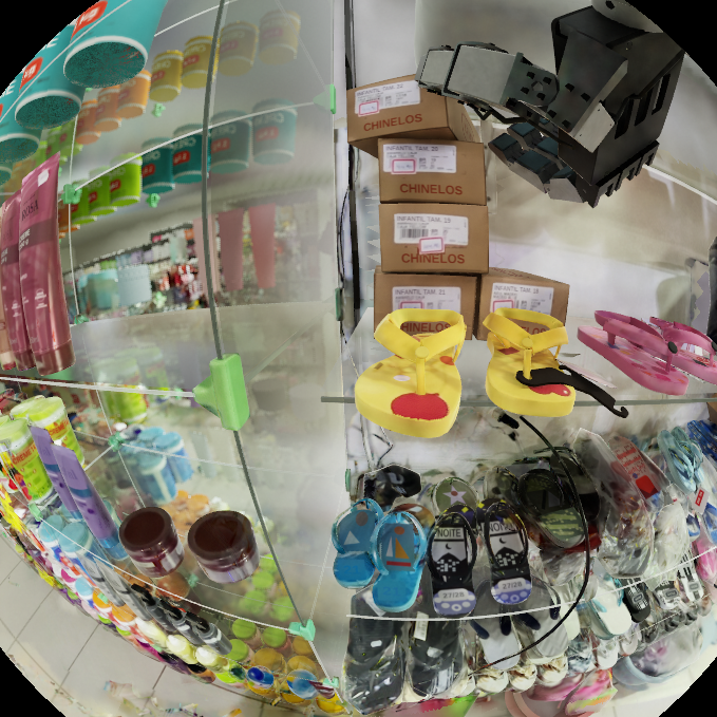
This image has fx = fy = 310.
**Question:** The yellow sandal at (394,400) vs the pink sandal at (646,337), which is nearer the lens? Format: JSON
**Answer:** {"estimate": "yellow sandal"}

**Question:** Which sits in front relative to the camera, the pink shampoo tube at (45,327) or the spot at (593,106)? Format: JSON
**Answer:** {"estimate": "spot at (593,106)"}

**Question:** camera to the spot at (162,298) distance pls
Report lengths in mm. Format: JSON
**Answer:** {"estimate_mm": 468}

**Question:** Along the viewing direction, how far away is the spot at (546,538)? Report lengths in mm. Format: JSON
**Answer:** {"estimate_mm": 313}

